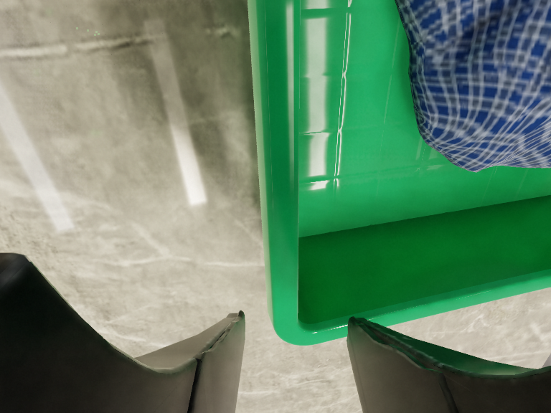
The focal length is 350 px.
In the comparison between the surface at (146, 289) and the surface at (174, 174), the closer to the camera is the surface at (174, 174).
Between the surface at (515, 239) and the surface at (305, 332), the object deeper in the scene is the surface at (515, 239).
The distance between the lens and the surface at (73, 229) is 17 cm.
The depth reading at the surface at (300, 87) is 16 cm.
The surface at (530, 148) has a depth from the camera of 16 cm.
